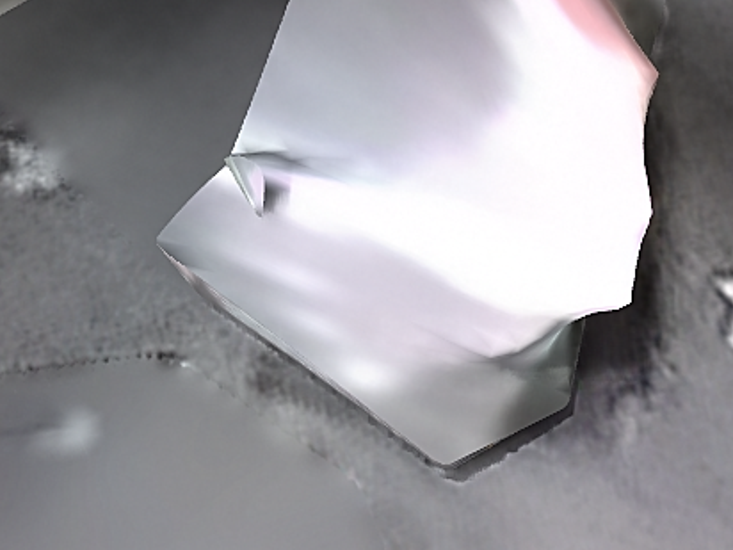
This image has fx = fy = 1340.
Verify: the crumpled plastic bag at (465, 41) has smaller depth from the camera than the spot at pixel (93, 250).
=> yes
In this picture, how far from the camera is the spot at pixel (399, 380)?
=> Looks like 0.319 metres.
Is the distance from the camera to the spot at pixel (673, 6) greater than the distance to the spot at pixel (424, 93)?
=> yes
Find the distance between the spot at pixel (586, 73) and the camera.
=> Roughly 0.308 metres from the viewpoint.
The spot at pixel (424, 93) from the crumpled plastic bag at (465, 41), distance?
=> Looks like 0.016 metres.
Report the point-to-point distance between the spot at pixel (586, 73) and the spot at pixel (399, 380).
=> 0.083 metres
